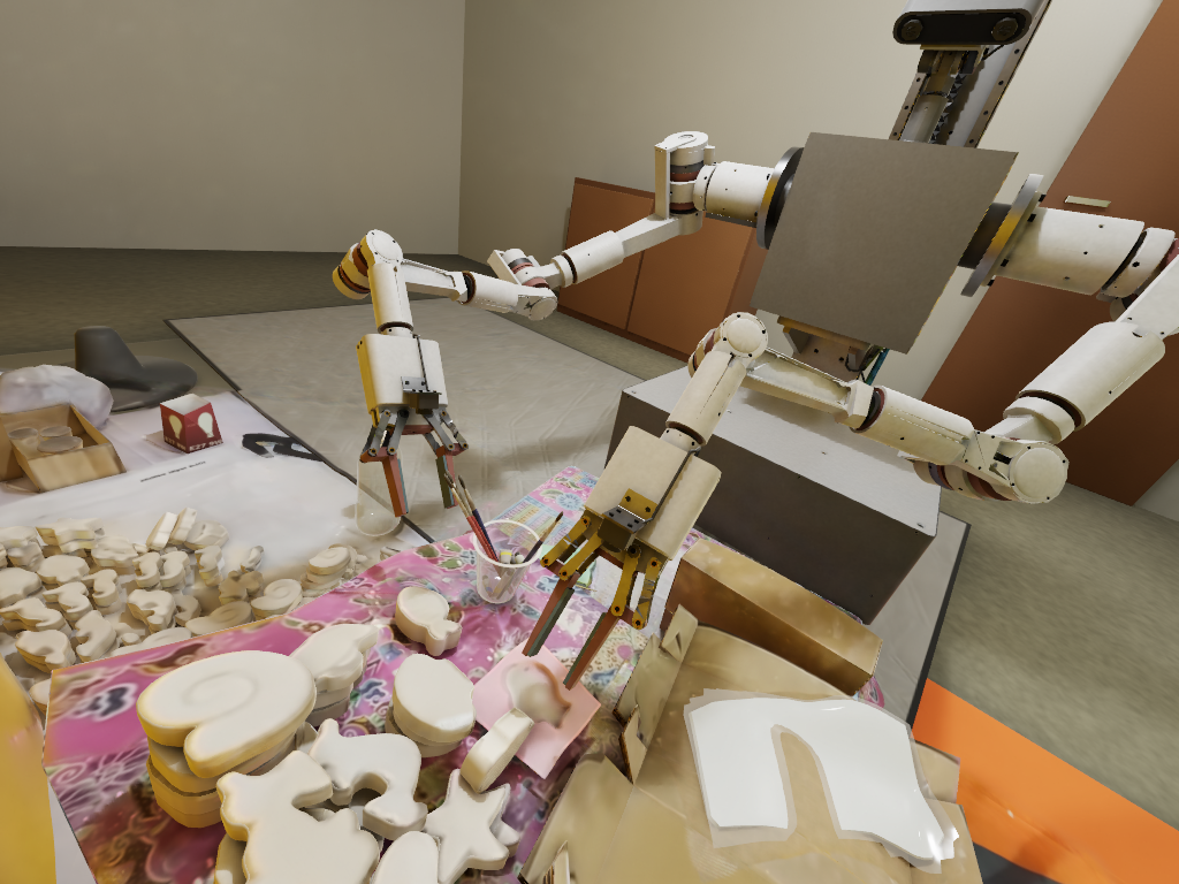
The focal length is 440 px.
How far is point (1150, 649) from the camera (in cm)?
108.1
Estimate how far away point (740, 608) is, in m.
0.524
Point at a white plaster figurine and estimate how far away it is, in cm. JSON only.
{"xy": [432, 687], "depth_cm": 33.5}
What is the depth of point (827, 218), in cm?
71.5
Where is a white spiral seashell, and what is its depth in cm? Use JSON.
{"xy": [252, 701], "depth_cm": 27.7}
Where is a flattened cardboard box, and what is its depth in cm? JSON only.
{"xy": [651, 841], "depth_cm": 32.4}
